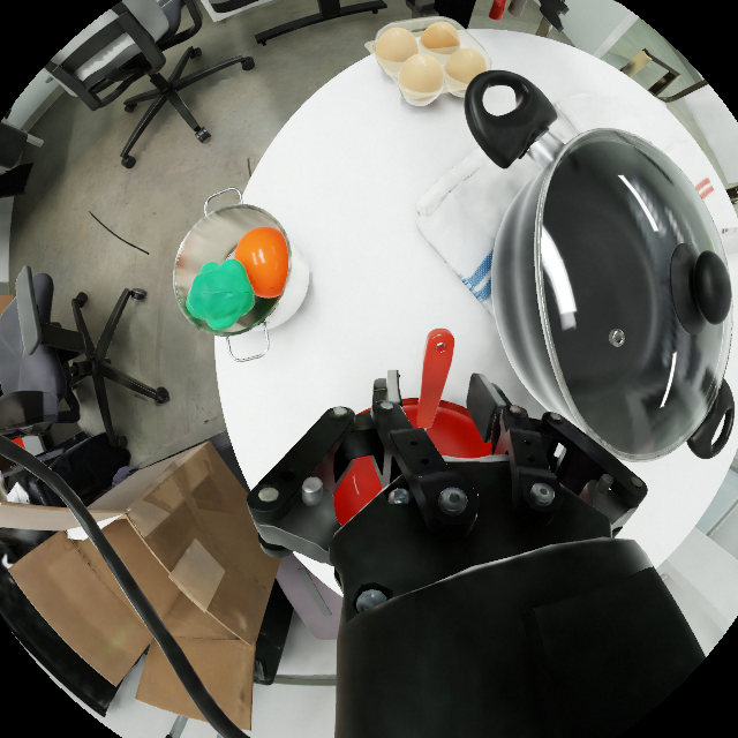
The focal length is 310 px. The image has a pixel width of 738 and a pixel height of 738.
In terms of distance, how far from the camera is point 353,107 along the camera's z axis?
0.222 metres

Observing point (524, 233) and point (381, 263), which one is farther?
point (381, 263)

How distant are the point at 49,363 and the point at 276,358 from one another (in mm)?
823

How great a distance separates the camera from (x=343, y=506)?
0.818 ft

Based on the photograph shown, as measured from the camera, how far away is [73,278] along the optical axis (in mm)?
931

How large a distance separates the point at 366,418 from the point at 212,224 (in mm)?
185

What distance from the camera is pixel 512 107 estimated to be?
214 millimetres

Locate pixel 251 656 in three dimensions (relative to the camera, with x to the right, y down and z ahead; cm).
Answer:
(-15.5, 38.0, 25.5)

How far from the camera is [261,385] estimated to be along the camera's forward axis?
263mm

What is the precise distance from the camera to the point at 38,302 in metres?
0.478

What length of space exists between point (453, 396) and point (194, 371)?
100.7 cm

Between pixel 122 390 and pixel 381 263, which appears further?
pixel 122 390

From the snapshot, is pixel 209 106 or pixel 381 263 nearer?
pixel 381 263

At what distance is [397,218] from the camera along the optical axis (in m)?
0.239

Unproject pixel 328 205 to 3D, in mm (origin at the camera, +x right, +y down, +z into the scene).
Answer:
(-36, -142, 239)

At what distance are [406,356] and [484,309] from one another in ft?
0.263

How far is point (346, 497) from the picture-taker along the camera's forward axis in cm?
25.5
